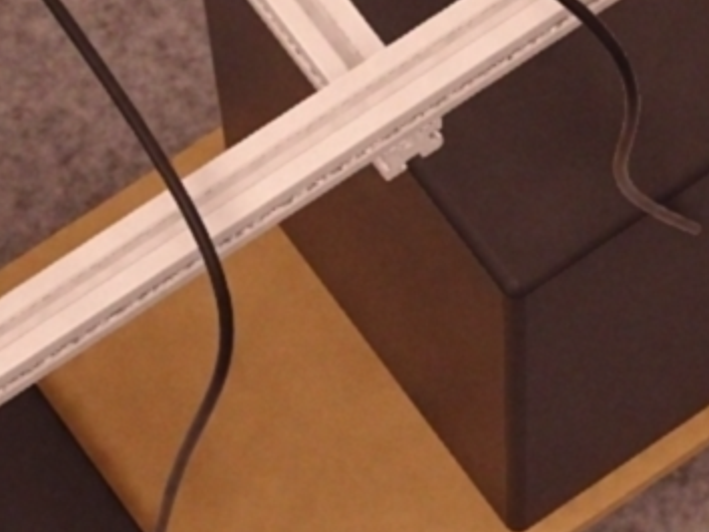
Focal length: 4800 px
<question>How far away from the viewer does the point at [448, 388] sit? Answer in centimeters. Just the number.</question>
<answer>182</answer>
<question>Given the point at [621, 261] and the point at [29, 219], return the one farther from the camera.</question>
<answer>point at [29, 219]</answer>
<question>How far is the point at [418, 412] from where the picture was taken? Answer in centimeters. Just the number.</question>
<answer>191</answer>
